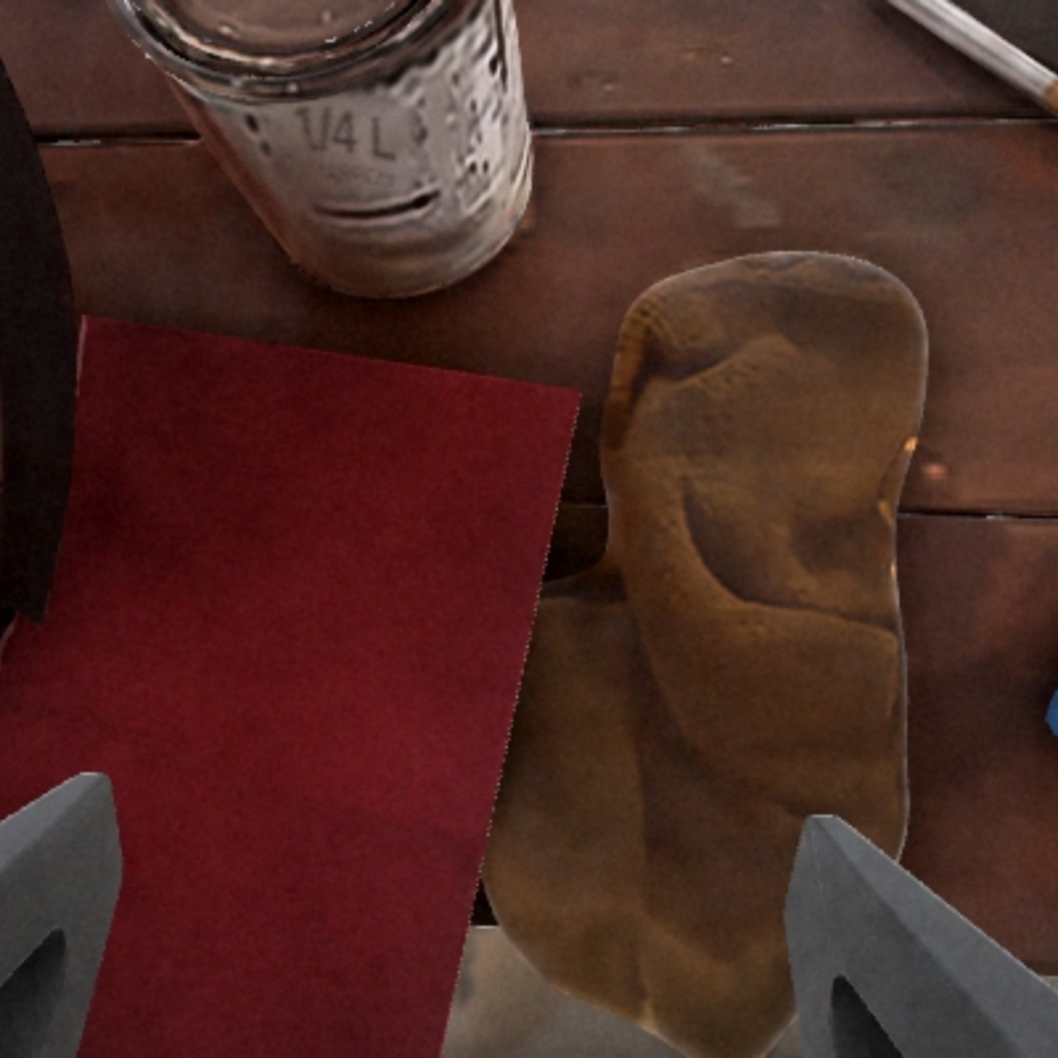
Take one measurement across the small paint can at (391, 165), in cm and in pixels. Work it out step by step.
Physical size ≈ 7.4 cm
Endpoints: (249, 202), (528, 131)
Size in the image = √((528 - 249)² + (202 - 131)²) = 288 px
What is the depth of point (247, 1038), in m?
0.267
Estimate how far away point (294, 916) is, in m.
0.268
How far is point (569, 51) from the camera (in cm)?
31.5
